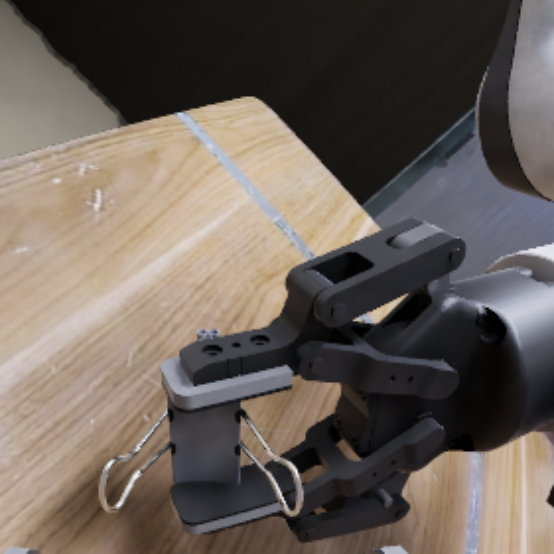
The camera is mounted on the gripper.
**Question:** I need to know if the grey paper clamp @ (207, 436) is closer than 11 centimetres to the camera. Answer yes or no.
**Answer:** no

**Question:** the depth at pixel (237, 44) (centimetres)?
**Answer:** Roughly 187.2 centimetres.

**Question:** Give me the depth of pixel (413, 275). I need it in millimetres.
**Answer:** It's 181 millimetres away.

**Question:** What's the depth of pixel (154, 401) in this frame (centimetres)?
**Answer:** About 29.6 centimetres.

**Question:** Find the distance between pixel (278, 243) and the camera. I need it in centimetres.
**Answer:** I'd say 50.4 centimetres.

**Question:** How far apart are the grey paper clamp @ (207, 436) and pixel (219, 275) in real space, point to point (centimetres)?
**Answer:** The distance is about 22.4 centimetres.

